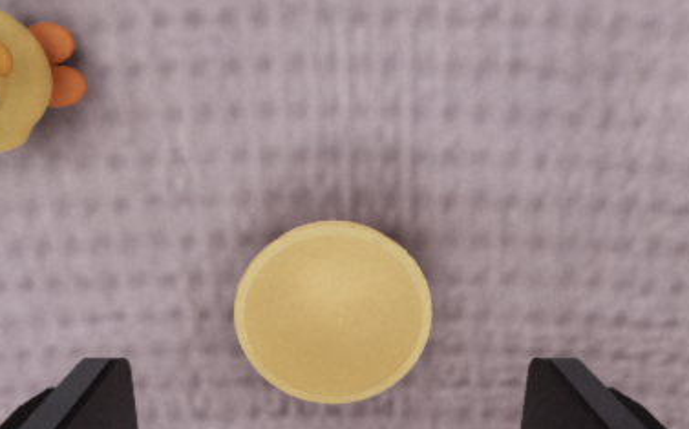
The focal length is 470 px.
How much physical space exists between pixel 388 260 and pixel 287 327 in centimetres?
3.5

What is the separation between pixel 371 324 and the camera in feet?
0.44

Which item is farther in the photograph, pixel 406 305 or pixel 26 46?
pixel 406 305

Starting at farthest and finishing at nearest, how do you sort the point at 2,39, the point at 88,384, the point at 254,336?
the point at 254,336 → the point at 2,39 → the point at 88,384

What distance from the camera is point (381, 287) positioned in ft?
0.43

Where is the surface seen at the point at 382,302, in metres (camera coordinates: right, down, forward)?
(0.011, 0.025, 0.133)

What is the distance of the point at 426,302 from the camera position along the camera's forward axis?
4.55 inches

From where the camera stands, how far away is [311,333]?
13.4 cm

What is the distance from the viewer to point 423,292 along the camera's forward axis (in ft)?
0.38

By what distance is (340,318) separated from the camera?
0.14 m

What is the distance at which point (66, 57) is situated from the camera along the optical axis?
11.1 cm

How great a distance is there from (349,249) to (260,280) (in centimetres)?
2.6

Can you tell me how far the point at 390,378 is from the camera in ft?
0.40

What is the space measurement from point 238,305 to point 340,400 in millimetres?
37

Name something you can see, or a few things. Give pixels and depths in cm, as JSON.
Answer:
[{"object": "yellow bowl", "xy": [339, 302], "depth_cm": 13.4}]

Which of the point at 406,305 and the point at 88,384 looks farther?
the point at 406,305

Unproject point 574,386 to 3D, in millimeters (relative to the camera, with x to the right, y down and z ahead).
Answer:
(36, 27, 76)
